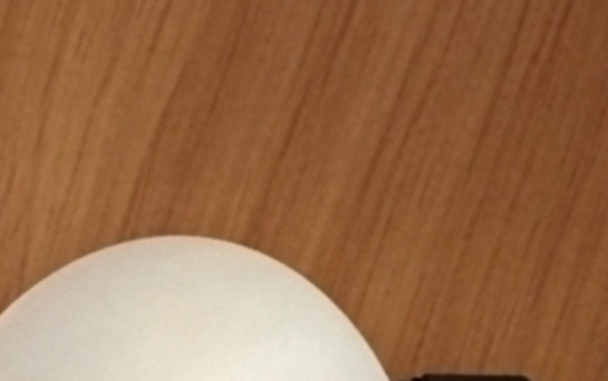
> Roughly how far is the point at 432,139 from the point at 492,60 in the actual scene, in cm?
Straight line: 1.3 cm.
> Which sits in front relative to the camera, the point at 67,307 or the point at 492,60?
The point at 67,307 sits closer.
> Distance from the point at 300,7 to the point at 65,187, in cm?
About 3.6 cm, straight-line.
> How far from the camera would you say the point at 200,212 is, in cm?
It's about 17.8 cm away.
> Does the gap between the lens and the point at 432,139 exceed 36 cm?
No
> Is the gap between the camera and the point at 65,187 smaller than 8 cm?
No
